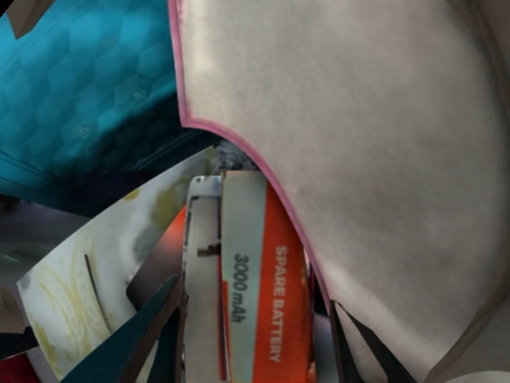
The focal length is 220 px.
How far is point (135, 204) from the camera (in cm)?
13.0
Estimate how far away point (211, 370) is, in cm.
10.5
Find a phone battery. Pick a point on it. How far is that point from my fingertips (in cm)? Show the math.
Where the fingertips would meet: pixel (256, 284), depth: about 10.0 cm
Phone battery: pixel (274, 333), depth: about 10.7 cm
Forward = object depth - fingertip depth = 10.7 - 10.0 = 0.7 cm
Right of the fingertips: about 0.9 cm
Down from the fingertips: about 3.1 cm
Straight-line distance = sqrt(forward^2 + right^2 + down^2) = sqrt(0.7^2 + 0.9^2 + 3.1^2) = 3.3 cm
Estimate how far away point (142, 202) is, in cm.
13.0
